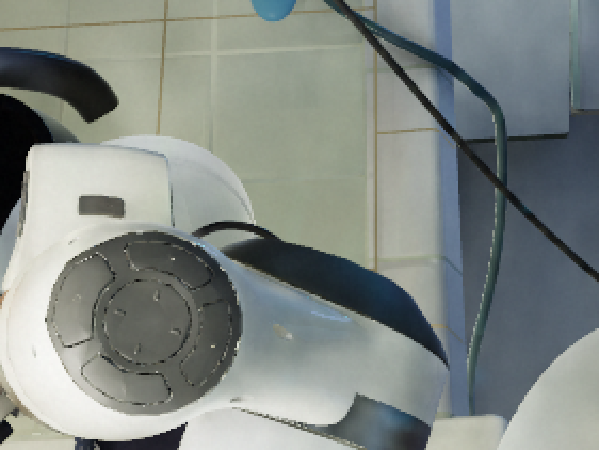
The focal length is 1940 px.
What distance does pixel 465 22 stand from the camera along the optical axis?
84.92 inches

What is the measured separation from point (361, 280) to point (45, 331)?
134 millimetres

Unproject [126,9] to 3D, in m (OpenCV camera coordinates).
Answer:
(-0.124, -0.155, 1.397)

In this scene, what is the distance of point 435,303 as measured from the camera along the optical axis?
4.080 ft

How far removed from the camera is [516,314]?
89.20 inches

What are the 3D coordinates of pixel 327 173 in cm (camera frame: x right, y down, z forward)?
(1.9, -3.4, 130.6)

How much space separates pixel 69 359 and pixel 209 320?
2.09 inches

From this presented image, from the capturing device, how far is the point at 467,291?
2.29 meters

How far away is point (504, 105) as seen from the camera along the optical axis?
230.5 centimetres

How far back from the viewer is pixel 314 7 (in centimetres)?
138.0

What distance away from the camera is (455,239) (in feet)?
4.23

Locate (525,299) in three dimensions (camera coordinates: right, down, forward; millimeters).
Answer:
(266, 88, 2274)

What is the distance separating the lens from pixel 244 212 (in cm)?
109.4

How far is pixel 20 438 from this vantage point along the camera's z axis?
1236mm
